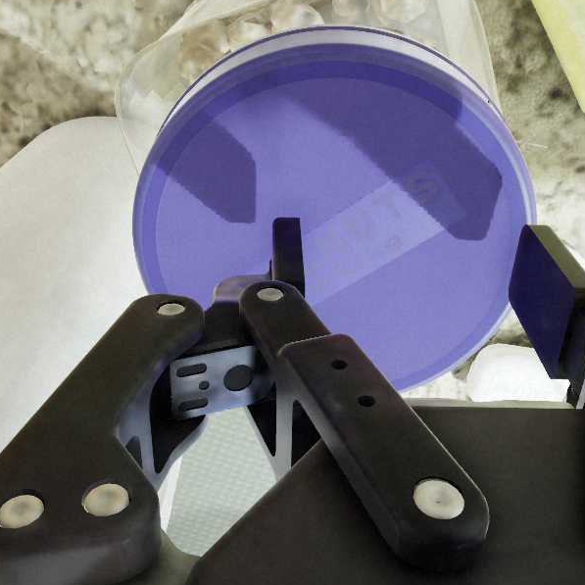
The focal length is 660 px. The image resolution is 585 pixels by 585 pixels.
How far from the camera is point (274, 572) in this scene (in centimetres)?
7.4

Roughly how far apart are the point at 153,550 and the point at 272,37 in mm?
135

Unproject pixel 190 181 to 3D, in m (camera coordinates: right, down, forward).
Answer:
(-0.027, -0.030, 0.177)

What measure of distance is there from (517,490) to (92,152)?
0.266 m

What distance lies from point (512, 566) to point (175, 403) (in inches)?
2.62

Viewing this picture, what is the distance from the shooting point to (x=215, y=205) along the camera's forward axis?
0.591ft

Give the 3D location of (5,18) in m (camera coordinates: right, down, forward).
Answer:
(-0.140, -0.134, 0.322)

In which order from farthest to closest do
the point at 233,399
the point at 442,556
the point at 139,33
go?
the point at 139,33 → the point at 233,399 → the point at 442,556

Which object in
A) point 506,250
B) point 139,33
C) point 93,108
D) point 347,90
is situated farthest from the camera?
point 93,108

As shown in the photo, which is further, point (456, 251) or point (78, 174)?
point (78, 174)

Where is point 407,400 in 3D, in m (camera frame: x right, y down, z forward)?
(0.018, 0.017, 0.103)

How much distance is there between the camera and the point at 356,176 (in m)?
0.174

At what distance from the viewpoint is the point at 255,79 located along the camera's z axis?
0.161m

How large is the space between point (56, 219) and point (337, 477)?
19.5cm

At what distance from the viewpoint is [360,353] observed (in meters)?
0.100

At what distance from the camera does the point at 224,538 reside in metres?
0.080

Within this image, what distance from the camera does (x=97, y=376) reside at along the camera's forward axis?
10.1cm

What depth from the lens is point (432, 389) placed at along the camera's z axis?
435 millimetres

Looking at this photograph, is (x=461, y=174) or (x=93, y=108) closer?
(x=461, y=174)

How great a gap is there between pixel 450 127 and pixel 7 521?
133 millimetres

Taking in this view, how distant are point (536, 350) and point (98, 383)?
0.333 ft

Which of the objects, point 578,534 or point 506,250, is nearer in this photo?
point 578,534

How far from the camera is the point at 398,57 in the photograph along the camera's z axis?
0.158 metres
